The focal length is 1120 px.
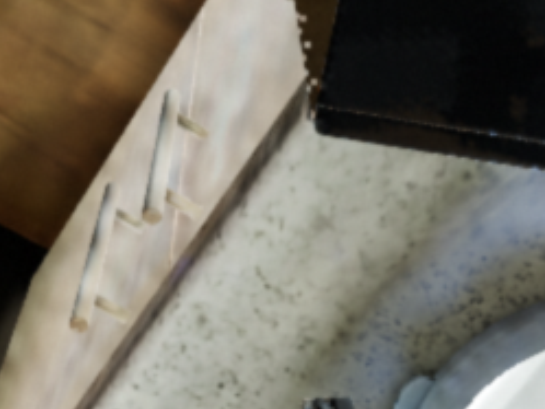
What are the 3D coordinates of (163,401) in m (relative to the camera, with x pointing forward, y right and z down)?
(0.535, -0.053, 0.095)

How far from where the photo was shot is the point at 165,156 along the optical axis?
723 mm

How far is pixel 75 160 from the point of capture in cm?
142.1

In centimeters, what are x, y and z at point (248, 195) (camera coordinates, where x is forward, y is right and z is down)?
(49.1, -1.1, -0.4)

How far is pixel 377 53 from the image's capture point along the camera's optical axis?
16.8cm

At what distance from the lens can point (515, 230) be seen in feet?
1.637

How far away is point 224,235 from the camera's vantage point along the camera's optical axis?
0.498 meters

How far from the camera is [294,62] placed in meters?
0.679

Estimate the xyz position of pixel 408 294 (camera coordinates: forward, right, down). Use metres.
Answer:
(0.512, 0.062, 0.041)

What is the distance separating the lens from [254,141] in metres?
0.664

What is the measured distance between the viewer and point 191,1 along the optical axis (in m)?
1.336

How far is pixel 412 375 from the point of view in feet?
1.725
